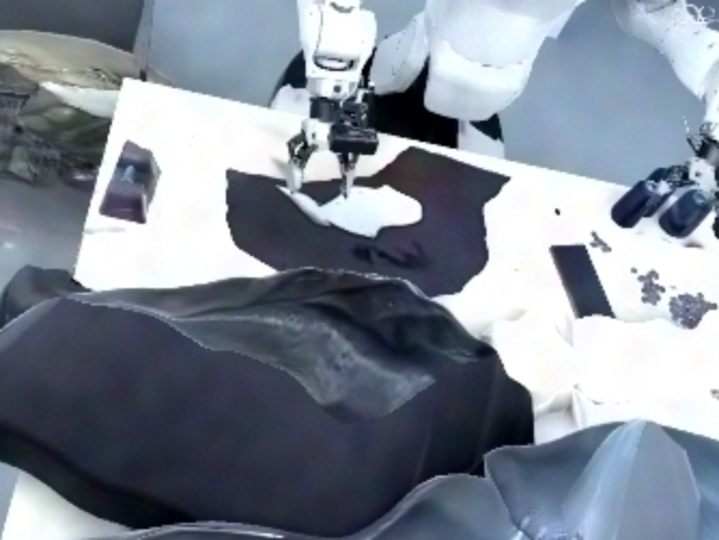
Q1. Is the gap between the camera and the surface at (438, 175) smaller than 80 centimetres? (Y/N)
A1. N.

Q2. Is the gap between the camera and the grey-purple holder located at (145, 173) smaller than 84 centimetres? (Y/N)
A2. N.

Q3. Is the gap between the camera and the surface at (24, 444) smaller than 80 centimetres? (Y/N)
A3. N.

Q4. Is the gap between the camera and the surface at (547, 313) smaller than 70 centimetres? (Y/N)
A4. N.

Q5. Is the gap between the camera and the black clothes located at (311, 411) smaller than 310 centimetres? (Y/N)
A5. Y.

